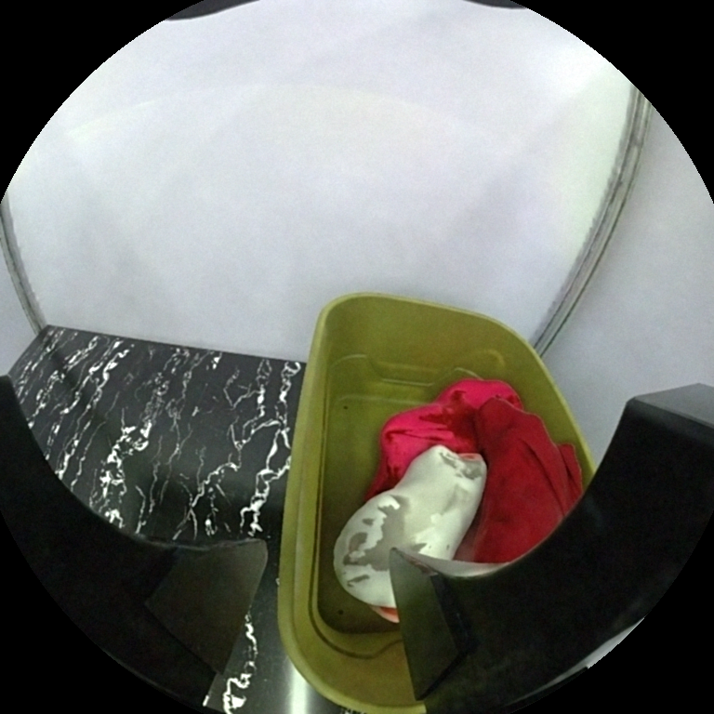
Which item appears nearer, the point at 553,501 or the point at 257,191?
the point at 553,501

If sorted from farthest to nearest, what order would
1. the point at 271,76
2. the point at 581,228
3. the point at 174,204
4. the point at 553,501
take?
the point at 581,228 → the point at 174,204 → the point at 271,76 → the point at 553,501

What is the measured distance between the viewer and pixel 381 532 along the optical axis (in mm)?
150

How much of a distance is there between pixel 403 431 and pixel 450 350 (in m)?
0.156

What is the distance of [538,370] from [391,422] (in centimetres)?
19.6

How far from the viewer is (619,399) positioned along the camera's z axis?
0.853 feet

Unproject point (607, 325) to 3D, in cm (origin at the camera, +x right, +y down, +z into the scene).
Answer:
(40.4, -5.0, 29.6)

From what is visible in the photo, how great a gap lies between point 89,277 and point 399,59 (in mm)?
620

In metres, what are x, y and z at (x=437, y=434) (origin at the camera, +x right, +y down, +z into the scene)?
(0.084, 0.082, 0.265)

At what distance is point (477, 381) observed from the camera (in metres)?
0.349

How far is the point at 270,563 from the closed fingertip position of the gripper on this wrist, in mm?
208

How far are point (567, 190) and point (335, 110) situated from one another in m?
0.346

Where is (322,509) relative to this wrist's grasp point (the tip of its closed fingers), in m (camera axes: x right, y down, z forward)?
(-0.027, 0.097, 0.179)

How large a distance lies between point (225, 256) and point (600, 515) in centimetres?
41.9

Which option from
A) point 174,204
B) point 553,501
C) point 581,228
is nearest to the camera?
point 553,501

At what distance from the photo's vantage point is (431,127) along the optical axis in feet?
0.750

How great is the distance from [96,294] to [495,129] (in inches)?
28.77

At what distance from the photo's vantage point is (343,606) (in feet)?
0.632

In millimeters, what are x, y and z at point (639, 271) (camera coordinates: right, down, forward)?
(423, -128, 225)

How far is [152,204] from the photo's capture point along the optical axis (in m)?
0.263

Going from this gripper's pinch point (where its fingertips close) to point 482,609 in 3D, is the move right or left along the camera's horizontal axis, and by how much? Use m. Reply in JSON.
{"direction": "right", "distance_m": 0.032}

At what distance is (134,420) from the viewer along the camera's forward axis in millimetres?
292

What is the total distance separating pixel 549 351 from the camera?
434 millimetres

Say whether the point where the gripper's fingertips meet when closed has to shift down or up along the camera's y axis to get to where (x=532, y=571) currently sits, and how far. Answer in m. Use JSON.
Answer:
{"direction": "up", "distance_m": 0.053}

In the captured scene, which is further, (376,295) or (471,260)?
(471,260)

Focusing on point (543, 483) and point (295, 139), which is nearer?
point (543, 483)

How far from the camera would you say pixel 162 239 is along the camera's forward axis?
11.98 inches
